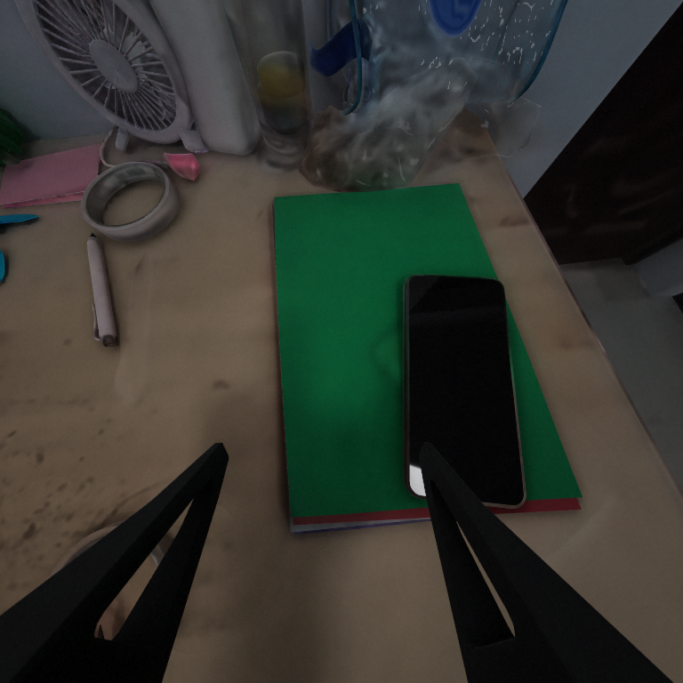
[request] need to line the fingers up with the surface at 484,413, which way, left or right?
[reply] right
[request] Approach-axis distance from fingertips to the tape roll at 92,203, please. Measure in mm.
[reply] The tape roll at 92,203 is 217mm ahead.
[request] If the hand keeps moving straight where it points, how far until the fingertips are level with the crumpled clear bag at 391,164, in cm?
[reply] That'd be 21.9cm.
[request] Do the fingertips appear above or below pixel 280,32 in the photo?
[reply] The fingertips appear below pixel 280,32 in the photo.
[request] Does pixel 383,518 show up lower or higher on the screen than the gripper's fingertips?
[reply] Pixel 383,518 is lower in the frame.
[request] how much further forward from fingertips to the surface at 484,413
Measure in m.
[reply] 0.040m.
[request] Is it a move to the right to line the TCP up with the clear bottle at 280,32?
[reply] No
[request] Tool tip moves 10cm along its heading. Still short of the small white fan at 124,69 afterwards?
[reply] Yes
